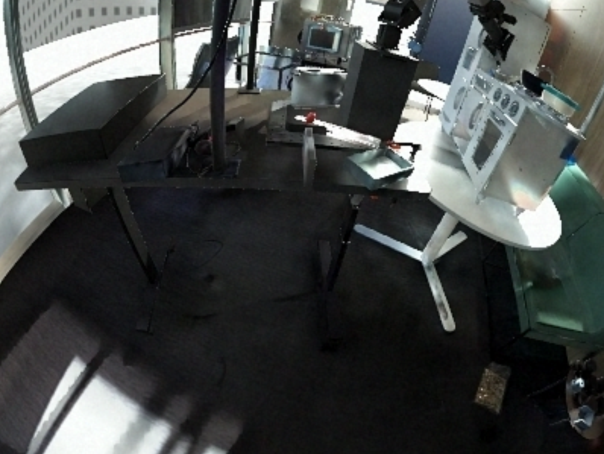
Prompt: What's the depth of the open square box located at (381, 170) in this frame?
(a) 638 mm
(b) 1121 mm
Response: (a)

Prompt: Along the viewing direction, how far away is point (279, 146)?
(a) 438 mm
(b) 1027 mm
(c) 671 mm
(d) 286 mm
Response: (c)

Prompt: What's the 3D distance the open square box located at (381, 170) to point (348, 227)?
(a) 659 mm
(b) 421 mm
Response: (b)

Prompt: Calculate the distance from point (322, 131) to point (330, 123).
(a) 61 mm
(b) 34 mm
(c) 19 mm
Response: (b)

